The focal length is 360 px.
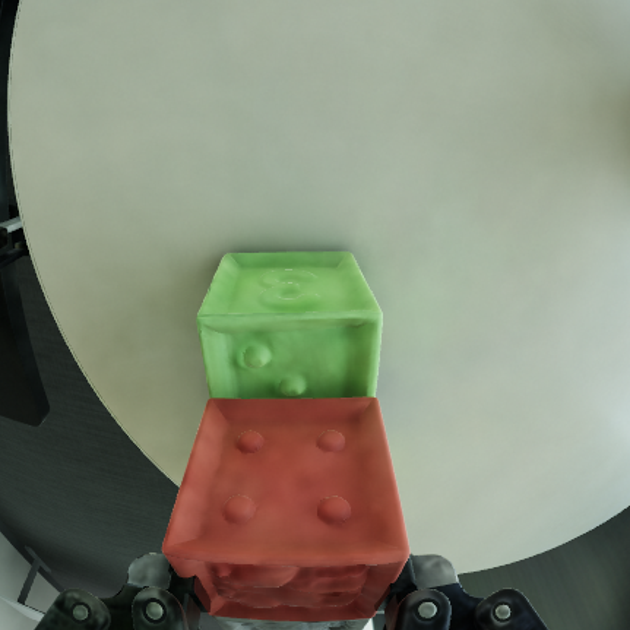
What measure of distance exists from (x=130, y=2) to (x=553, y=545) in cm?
64.9

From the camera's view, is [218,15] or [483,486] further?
[483,486]

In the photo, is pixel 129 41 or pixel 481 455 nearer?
pixel 129 41

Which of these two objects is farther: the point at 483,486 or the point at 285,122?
the point at 483,486

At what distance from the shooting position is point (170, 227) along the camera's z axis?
13.9cm

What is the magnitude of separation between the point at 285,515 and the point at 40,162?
0.550ft

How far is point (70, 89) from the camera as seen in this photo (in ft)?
0.348

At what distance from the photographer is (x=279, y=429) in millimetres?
104

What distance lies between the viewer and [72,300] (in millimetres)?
150

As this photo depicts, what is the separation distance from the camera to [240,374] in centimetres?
11.1

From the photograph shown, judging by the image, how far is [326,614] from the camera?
8.8 cm

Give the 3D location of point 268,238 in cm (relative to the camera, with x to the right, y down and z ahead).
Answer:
(-1.9, -3.1, 14.5)

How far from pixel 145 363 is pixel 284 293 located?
95mm

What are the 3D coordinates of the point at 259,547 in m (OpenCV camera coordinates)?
(-0.011, 0.051, 0.068)

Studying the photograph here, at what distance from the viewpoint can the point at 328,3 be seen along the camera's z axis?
102 millimetres

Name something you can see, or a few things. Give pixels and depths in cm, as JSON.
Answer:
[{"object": "red block", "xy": [326, 509], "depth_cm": 7.7}, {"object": "green block", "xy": [279, 301], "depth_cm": 11.4}]

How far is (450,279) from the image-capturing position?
15.9 centimetres

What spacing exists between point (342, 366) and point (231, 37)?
0.414 ft
